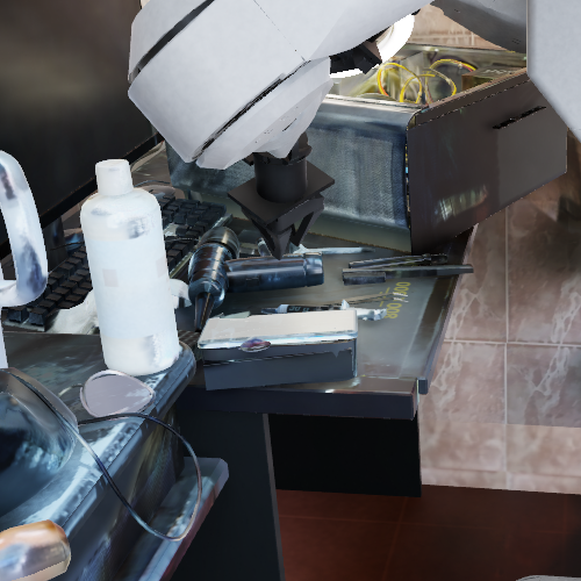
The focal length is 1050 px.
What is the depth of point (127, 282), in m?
0.929
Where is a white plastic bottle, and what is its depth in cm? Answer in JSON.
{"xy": [131, 315], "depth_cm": 94.1}
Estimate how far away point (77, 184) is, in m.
1.334
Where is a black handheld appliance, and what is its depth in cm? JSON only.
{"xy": [221, 271], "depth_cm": 125.6}
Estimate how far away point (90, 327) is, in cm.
111.4
